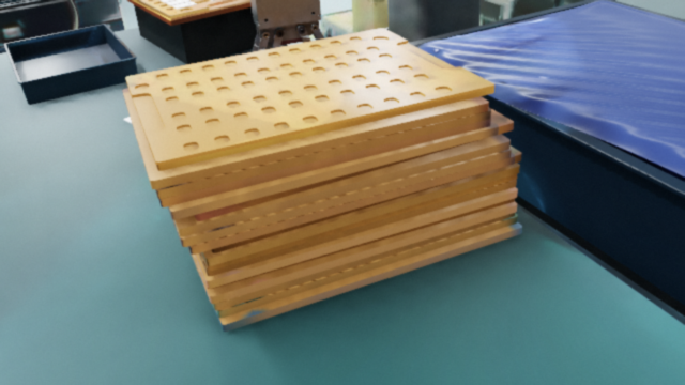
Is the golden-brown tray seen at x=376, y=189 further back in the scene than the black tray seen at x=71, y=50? No
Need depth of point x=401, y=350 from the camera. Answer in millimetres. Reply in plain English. I'd estimate 551 mm.
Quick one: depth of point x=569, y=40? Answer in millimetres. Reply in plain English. It's about 1027 mm away.
